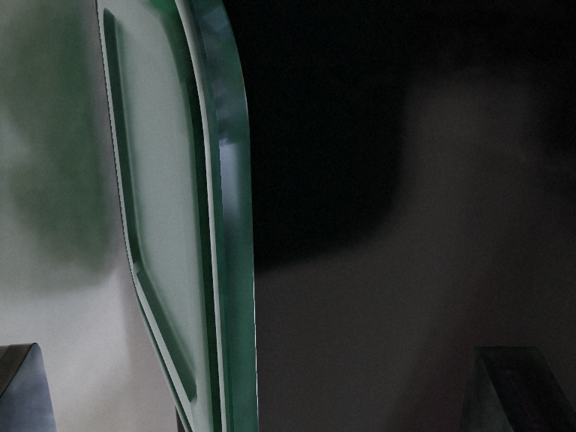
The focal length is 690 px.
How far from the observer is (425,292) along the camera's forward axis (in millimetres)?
144

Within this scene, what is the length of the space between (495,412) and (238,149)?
4.1 centimetres

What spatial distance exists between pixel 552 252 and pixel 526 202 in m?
0.011

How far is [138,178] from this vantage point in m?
0.146

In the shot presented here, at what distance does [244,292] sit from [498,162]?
5.9cm

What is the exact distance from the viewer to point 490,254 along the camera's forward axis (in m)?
0.135

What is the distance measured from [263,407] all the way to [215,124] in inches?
4.45

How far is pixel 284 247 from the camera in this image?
153 millimetres

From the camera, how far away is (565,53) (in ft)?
0.377

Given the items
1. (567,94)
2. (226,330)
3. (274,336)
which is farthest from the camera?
(274,336)

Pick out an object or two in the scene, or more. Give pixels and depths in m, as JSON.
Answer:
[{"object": "green lid", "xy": [211, 387], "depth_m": 0.105}]

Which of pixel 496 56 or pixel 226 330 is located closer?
pixel 226 330

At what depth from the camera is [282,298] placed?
159 mm

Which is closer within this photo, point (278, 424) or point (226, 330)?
point (226, 330)

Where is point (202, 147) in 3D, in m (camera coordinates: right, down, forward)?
(-0.011, -0.009, 0.088)

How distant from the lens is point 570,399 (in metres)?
0.143

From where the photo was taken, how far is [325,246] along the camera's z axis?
149 mm

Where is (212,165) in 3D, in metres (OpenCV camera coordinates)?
(-0.009, -0.006, 0.081)
